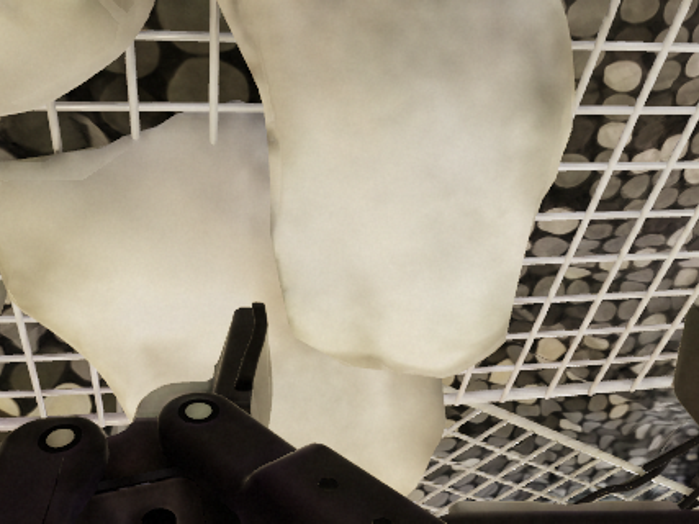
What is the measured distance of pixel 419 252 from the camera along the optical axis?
0.688 ft

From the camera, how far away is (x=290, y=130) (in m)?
0.203

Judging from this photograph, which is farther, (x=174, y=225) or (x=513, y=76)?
(x=174, y=225)

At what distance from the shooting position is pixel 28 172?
0.843ft

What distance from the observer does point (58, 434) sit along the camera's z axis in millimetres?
106

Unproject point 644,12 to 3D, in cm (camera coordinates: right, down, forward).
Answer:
(17.9, -15.2, 46.5)

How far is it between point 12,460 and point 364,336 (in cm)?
13.9

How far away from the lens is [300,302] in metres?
0.226

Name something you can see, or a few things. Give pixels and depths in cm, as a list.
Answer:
- white wire rack (562, 439): 52.7 cm
- black coat hanger (652, 474): 57.0 cm
- wire shelf (529, 336): 38.8 cm

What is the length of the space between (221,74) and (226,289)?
0.556 ft

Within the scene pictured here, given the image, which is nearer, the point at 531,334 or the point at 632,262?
the point at 531,334

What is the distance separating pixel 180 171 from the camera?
27.1 cm

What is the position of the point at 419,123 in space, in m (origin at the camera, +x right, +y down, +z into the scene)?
(0.018, -0.035, 0.193)

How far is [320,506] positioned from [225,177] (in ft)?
0.669

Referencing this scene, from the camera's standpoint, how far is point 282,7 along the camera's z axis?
18.4cm

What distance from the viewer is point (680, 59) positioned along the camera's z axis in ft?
1.597

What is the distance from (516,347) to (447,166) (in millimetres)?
539

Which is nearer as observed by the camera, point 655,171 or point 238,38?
point 238,38
